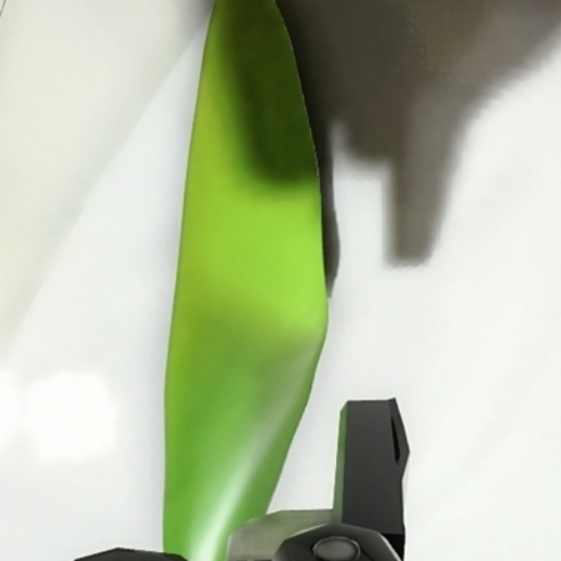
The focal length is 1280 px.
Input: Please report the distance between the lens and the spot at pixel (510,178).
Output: 20.3 centimeters
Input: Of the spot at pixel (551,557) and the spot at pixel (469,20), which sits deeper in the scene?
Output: the spot at pixel (551,557)
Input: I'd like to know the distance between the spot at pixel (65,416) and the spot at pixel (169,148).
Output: 4.8 centimeters
